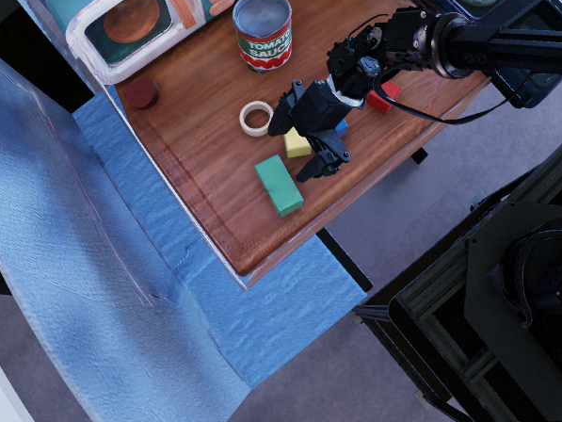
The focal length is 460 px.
* **estimated depth of pixel (345, 174):** 53.6 centimetres
* **the tomato sauce can at (258, 28) depth:** 50.1 centimetres
* **depth offset pixel (86, 53) relative to pixel (393, 19):** 16.8 centimetres
* **pixel (15, 78) or pixel (382, 154) in front:** pixel (382, 154)
* **sensor-to-pixel (183, 64) distance:** 57.2 centimetres
* **distance camera to pixel (195, 173):** 54.2 centimetres
